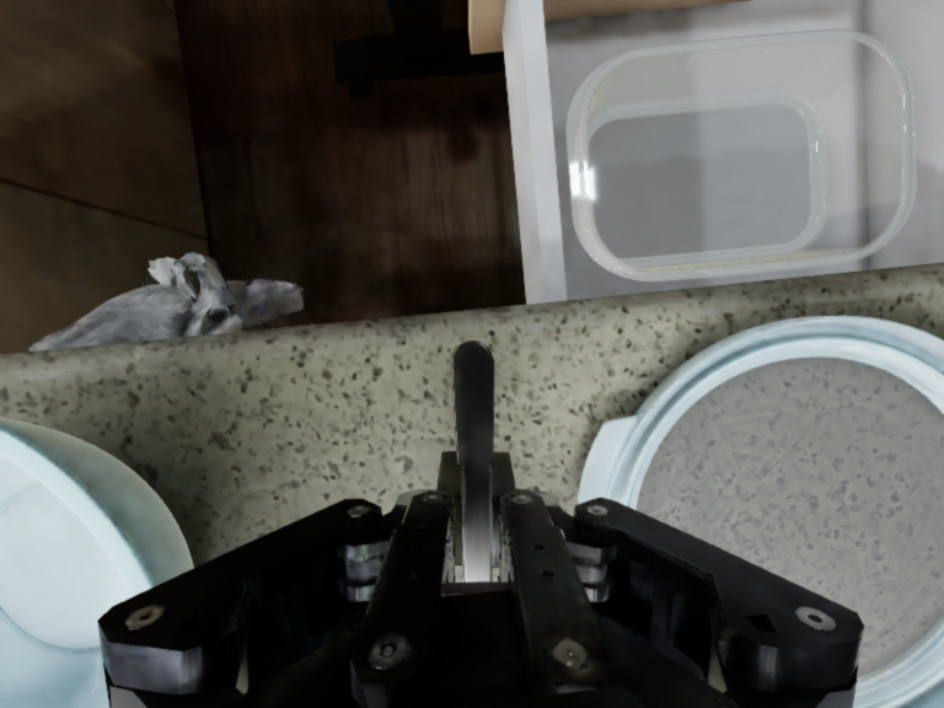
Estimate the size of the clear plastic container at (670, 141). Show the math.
Actual span ~ 19.4 cm
Edges: (569, 171), (916, 139)
Span in pixels = sqrt((916 - 569)**2 + (171 - 139)**2) = 348 px
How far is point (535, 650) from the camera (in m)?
0.07
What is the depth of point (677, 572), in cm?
10.2
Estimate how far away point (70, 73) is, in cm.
64.7
